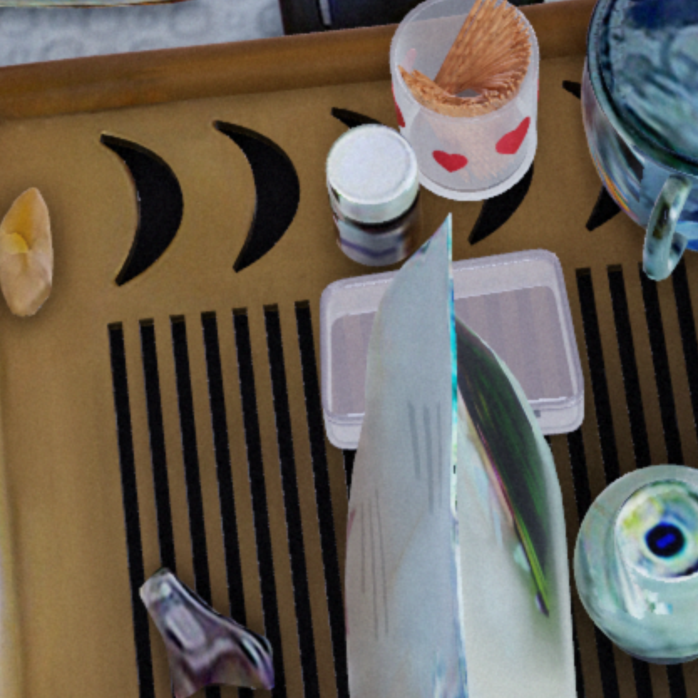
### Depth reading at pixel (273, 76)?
1194 mm.

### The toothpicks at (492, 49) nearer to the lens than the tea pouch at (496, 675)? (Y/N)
N.

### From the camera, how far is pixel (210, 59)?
1196 mm.

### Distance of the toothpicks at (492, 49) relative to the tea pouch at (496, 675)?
246 mm.

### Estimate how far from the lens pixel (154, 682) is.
1119 mm.

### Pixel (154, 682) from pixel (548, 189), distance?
207 mm.

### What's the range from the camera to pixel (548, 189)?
1178 mm.

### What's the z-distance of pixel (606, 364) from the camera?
1152 mm.

